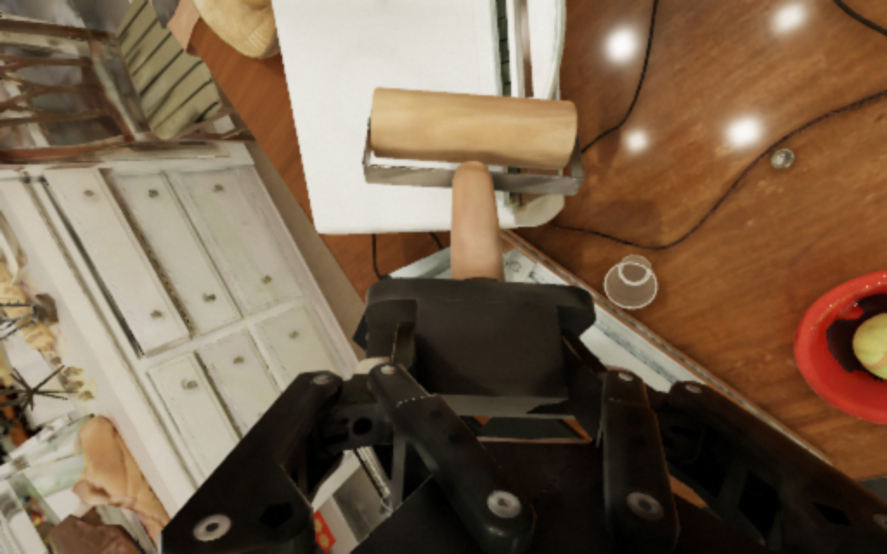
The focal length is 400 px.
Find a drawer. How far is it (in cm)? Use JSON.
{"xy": [208, 307], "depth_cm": 150.2}
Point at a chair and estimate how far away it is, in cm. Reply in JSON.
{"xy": [165, 70], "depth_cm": 132.4}
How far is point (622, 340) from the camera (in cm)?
48.4
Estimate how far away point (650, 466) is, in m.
0.082
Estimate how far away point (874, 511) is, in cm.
8.0
